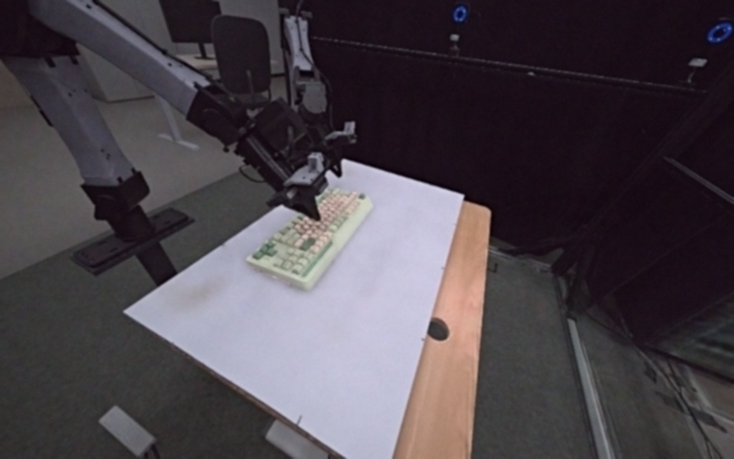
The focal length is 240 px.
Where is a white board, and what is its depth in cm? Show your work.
Pixel: (348, 323)
Edge pixels: (193, 263), (426, 333)
Span in the image = sqrt((426 - 193)^2 + (333 - 263)^2) = 243 px
True span ≈ 50.2 cm
Distance from the camera = focal length * true span / span in the image = 240 * 50.2 / 243 = 49.6 cm
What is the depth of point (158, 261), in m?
0.597
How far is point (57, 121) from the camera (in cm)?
38.1
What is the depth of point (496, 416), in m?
0.952
